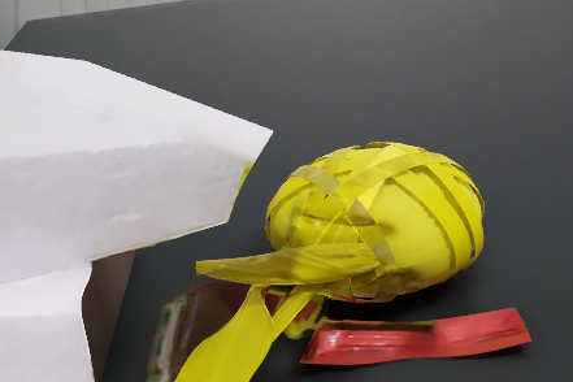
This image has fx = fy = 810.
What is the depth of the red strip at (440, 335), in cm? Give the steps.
True size ≈ 8.6 cm
Endpoints: (308, 344), (527, 330)
Size in the image = √((527 - 308)² + (344 - 330)²) = 219 px
Distance from the camera = focal length × true size / size in the image = 810 × 8.6 / 219 = 31.8 cm
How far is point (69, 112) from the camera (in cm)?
26.6
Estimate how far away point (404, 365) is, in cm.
32.1
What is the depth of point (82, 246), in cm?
25.2
